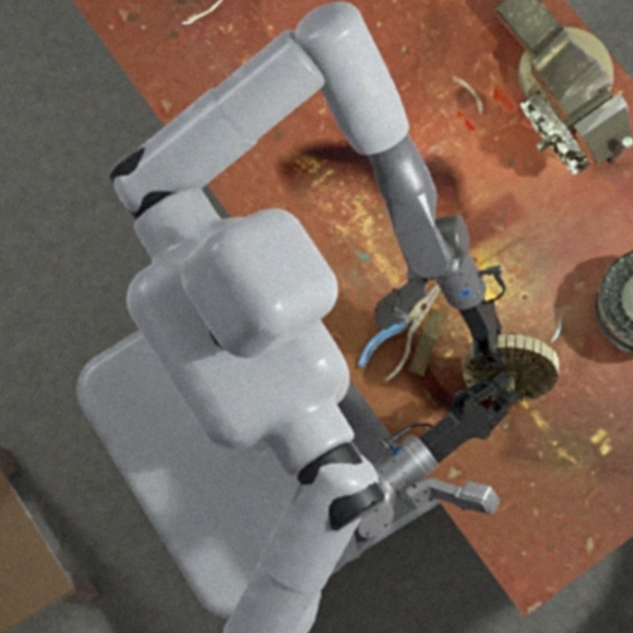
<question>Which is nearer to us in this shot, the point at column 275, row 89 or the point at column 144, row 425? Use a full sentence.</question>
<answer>Of the point at column 275, row 89 and the point at column 144, row 425, nearest the camera position is the point at column 275, row 89.</answer>
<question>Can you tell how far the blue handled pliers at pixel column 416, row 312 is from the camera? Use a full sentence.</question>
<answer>The blue handled pliers at pixel column 416, row 312 lies at roughly 4.38 m from the camera.</answer>
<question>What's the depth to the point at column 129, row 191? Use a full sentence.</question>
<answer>Looking through the camera, the point at column 129, row 191 is about 3.90 m away.</answer>
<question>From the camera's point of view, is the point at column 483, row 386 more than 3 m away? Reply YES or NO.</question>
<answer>YES</answer>
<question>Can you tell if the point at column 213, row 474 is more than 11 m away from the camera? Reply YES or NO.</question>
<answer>NO</answer>
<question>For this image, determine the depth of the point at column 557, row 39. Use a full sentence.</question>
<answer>From the lens, the point at column 557, row 39 is about 4.31 m away.</answer>
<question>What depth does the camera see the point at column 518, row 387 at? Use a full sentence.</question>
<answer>Relative to the camera, the point at column 518, row 387 sits at a depth of 4.26 m.</answer>
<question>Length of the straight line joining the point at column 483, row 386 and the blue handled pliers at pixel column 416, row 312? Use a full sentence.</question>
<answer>The real-world distance between the point at column 483, row 386 and the blue handled pliers at pixel column 416, row 312 is approximately 0.21 m.</answer>
